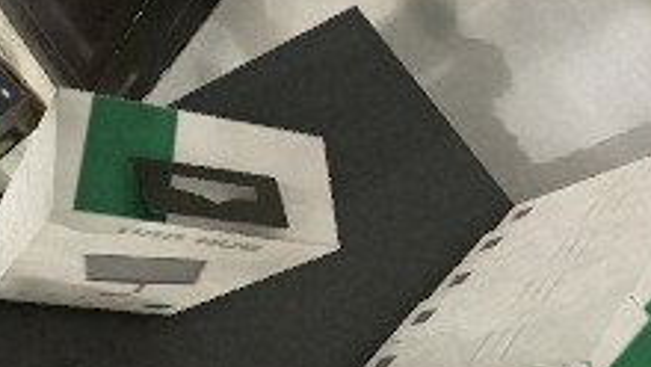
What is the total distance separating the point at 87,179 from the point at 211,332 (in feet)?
0.64

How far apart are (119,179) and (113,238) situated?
0.085ft

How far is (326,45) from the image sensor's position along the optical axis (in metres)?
0.49

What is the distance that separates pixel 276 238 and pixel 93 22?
3.284 feet

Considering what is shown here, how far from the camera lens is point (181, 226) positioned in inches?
7.75

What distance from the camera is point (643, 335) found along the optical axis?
11.74 inches

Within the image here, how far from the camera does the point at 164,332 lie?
13.44 inches

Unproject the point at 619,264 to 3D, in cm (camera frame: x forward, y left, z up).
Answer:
(33.5, -12.5, -3.4)

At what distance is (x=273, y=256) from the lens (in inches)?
9.22

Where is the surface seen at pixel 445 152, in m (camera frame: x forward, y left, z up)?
(0.518, -0.083, 0.025)

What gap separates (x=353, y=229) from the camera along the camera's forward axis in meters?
0.44

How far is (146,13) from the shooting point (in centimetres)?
90.8

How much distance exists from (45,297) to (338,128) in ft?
0.80

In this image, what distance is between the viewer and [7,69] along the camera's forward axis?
43.48 inches

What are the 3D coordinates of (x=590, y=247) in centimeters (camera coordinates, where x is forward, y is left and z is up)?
(37.6, -12.8, -3.0)

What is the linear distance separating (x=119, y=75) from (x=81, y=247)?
900mm

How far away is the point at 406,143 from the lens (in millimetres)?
499
